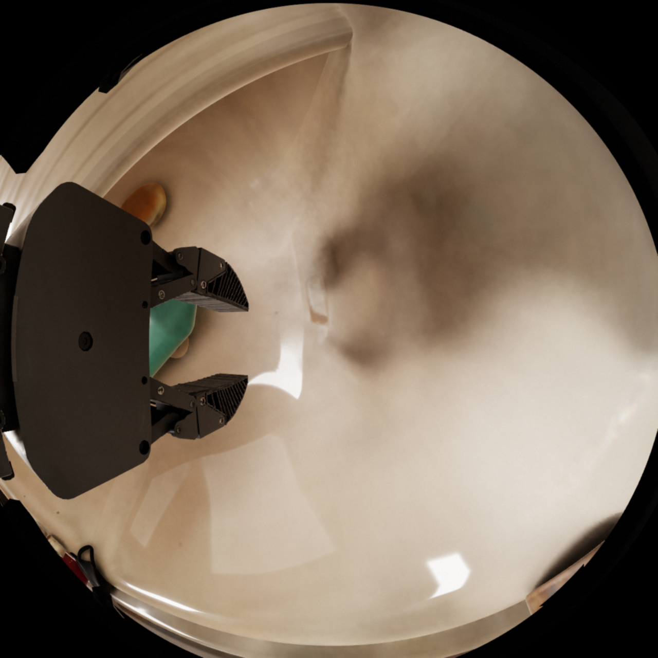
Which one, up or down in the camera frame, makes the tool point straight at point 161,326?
up
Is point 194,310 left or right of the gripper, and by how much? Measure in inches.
left 2.7
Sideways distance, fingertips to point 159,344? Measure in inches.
left 3.9
